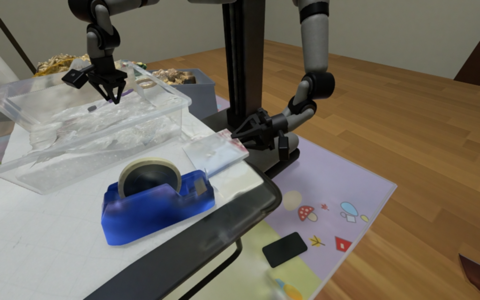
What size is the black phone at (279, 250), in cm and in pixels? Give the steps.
Real size ≈ 14.9 cm
Endpoints: (266, 258), (302, 239)
Size in the image = √((302 - 266)² + (258 - 239)²) = 41 px
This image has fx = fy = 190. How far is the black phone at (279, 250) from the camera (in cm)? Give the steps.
Depth = focal length × real size / size in the image = 190 × 14.9 / 41 = 69.0 cm
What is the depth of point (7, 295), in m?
0.26
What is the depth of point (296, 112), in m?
0.48
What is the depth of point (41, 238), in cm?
32.2
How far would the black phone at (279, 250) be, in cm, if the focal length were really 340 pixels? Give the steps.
Depth = focal length × real size / size in the image = 340 × 14.9 / 41 = 123.6 cm
